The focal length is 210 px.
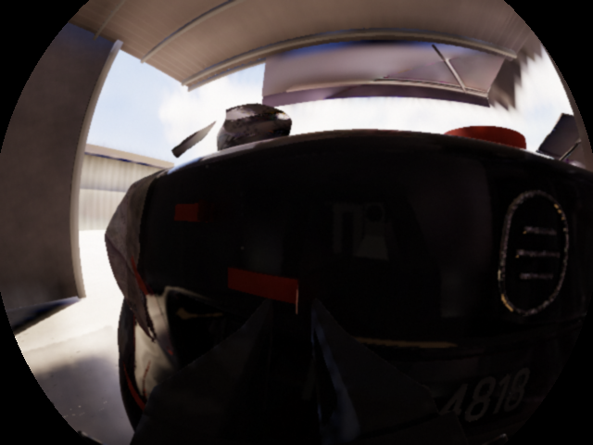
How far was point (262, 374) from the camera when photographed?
0.244 feet

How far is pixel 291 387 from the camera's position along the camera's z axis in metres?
0.17

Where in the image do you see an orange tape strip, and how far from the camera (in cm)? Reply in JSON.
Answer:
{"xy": [250, 284], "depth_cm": 14.0}

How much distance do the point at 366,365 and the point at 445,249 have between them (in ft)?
0.27

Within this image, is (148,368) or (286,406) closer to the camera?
(286,406)

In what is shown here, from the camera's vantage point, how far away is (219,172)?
0.16 meters

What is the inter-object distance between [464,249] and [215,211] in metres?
0.18

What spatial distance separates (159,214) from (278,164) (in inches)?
6.30

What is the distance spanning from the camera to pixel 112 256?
271mm

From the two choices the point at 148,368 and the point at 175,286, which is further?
the point at 148,368

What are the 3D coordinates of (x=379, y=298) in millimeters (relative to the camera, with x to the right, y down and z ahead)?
(47, 43, 107)

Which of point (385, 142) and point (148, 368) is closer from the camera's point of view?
point (385, 142)

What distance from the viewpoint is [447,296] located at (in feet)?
0.30

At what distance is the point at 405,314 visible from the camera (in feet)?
0.33

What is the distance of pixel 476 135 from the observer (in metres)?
0.12

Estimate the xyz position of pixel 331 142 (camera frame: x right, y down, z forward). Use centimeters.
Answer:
(2.2, -5.0, 12.3)

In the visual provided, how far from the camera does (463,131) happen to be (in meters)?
0.13

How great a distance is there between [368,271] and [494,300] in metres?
0.09
